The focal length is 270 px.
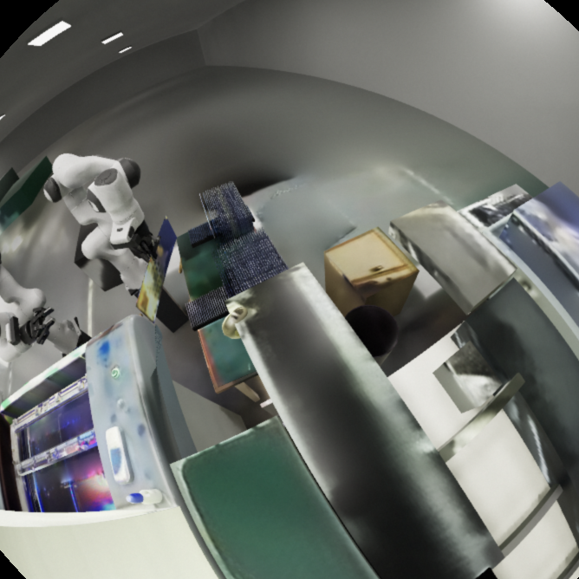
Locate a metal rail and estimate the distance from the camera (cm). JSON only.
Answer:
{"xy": [41, 411], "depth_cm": 51.3}

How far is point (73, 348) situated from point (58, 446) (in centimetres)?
80.2

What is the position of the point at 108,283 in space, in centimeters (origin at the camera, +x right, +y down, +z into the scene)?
(-148.5, -6.5, 186.1)

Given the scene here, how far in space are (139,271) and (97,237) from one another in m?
0.300

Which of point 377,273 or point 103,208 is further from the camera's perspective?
point 377,273

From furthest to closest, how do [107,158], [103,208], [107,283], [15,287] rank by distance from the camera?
1. [107,283]
2. [15,287]
3. [107,158]
4. [103,208]

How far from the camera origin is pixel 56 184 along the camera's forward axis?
2.222 feet

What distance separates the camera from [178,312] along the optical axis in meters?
1.517

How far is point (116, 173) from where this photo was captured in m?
0.539

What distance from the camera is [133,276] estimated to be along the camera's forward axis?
117.4 centimetres

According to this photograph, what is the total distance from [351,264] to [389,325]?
32.6 centimetres

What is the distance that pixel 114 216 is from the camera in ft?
1.971

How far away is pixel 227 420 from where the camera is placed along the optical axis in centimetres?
93.3

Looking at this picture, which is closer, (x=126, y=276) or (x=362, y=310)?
(x=362, y=310)

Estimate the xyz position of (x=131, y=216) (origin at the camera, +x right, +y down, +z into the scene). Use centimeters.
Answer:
(-43.0, -20.3, 62.5)

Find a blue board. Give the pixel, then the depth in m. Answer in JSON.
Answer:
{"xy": [150, 296], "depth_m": 0.792}

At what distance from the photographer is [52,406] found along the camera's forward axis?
522 millimetres

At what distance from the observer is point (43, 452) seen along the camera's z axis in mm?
436

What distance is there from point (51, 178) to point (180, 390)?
907mm
